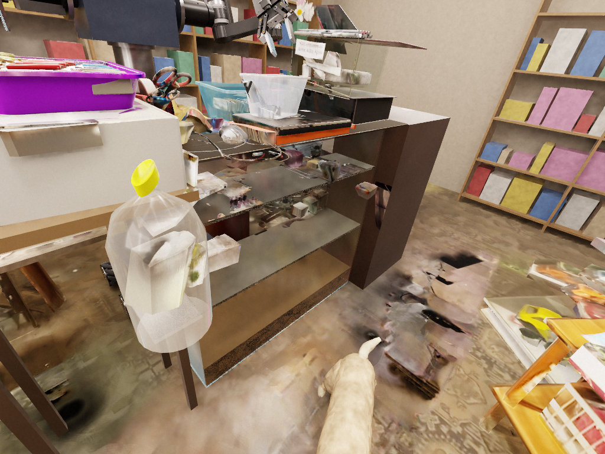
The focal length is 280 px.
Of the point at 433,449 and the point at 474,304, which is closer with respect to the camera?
the point at 433,449

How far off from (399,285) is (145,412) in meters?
1.57

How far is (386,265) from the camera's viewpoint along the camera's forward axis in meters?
2.02

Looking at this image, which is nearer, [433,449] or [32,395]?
[32,395]

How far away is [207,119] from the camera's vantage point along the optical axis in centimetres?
84.0

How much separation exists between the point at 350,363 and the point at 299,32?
1301 mm

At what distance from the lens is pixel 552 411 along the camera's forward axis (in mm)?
1005

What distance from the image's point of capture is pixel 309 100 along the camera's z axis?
120.6 cm

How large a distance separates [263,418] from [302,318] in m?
0.55

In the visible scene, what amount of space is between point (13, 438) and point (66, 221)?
3.737ft

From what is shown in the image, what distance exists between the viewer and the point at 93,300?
1580mm

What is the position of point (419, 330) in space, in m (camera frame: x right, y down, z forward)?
(0.673, 0.595, 1.622)

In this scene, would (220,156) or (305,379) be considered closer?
(220,156)

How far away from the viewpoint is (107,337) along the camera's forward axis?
4.578 feet

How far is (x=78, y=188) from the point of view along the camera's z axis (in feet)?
1.65

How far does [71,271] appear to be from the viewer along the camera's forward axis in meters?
1.75

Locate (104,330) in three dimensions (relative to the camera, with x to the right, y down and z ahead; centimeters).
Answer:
(-100.4, 52.5, 142.4)
